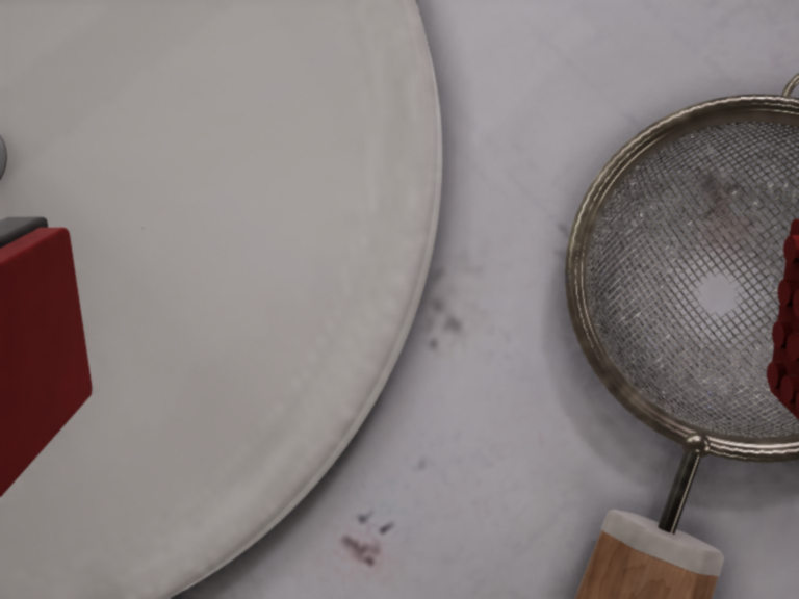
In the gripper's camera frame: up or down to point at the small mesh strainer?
down
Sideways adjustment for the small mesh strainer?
41 mm right
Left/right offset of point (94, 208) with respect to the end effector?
70 mm left
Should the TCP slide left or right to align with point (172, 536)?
left
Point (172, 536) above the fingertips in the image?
no
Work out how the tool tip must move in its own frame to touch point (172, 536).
49 mm left, 64 mm down and 34 mm forward
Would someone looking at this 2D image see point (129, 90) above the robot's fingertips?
yes
